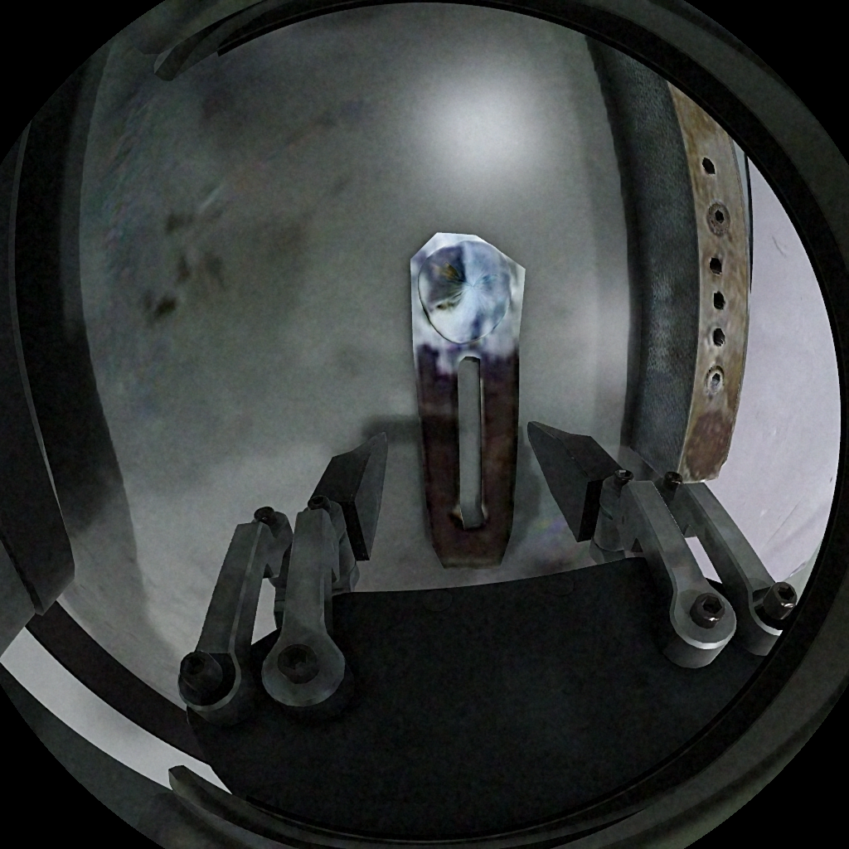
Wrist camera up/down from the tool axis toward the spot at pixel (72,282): up
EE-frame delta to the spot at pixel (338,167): 5 cm left / 11 cm up / 1 cm forward
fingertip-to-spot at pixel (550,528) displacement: 5 cm right / 6 cm down / 1 cm forward
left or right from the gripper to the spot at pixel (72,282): left
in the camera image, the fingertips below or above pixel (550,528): above
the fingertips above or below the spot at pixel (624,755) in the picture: above
